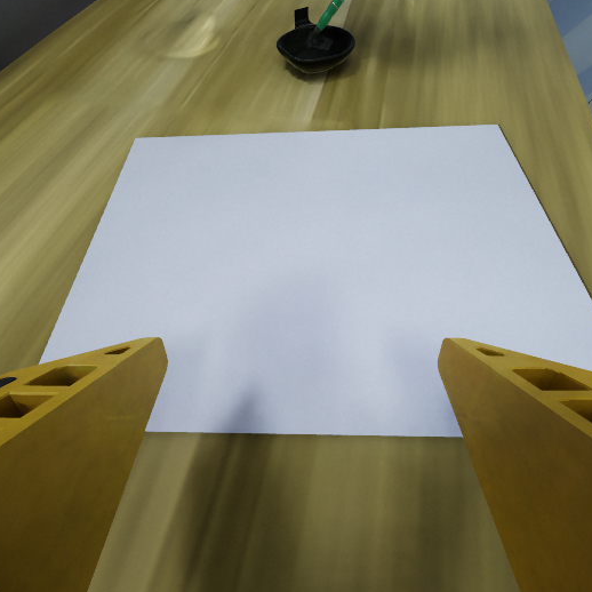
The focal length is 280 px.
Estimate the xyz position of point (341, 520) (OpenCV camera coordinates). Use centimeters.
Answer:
(1.9, 8.8, 13.7)

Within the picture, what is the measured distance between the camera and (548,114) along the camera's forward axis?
0.209m

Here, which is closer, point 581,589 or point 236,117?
point 581,589

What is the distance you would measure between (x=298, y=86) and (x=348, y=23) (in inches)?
5.46

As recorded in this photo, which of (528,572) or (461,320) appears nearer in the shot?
(528,572)

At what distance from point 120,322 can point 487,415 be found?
175 mm

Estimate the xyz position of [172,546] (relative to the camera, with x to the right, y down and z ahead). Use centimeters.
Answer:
(-5.1, 9.8, 13.7)

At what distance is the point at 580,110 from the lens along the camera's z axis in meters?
0.209

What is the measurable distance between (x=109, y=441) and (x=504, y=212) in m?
0.231

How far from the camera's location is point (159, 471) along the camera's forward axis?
14.6 cm

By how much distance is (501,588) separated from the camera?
129 millimetres

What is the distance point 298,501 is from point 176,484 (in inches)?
2.17

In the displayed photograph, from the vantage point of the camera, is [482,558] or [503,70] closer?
[482,558]

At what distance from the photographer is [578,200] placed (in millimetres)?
181

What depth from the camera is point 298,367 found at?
0.505ft

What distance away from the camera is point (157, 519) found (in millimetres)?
140

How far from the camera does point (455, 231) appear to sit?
17.5cm

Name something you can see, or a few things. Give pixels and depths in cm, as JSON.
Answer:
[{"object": "black ink dish", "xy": [300, 41], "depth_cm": 24.6}]
